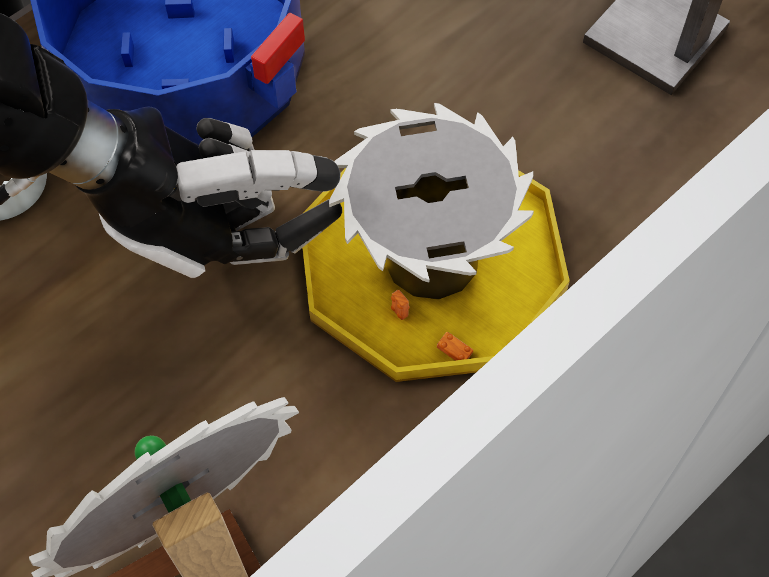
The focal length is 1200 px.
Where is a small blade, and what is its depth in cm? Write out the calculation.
Location: (498, 186)
Endpoints: (344, 172), (532, 215)
Apparent size = sqrt((532 - 344)^2 + (215 - 172)^2) = 193 px
True size ≈ 12.2 cm
Distance = focal length * true size / apparent size = 1200 * 12.2 / 193 = 75.9 cm
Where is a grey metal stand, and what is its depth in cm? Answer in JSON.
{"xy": [658, 26], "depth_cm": 91.5}
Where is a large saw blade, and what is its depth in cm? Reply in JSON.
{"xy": [222, 448], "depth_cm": 62.0}
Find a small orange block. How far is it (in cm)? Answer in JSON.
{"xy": [448, 347], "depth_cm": 79.1}
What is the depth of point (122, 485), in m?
0.568
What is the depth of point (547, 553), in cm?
59.4
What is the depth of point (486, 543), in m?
0.426
